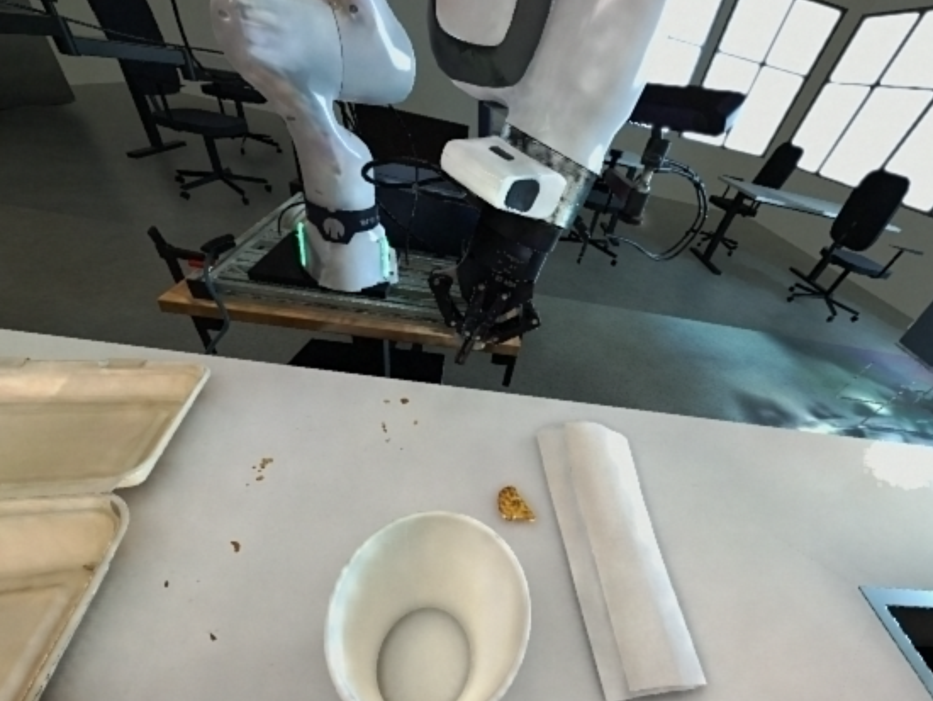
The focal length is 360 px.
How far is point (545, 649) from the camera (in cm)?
25.6
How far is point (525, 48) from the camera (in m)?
0.249
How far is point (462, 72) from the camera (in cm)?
27.9
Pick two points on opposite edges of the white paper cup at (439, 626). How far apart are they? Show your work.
Physical size ~ 8.7 cm
Opposite edges: (324, 626), (530, 626)
Size in the image = 530 - 324 = 206 px
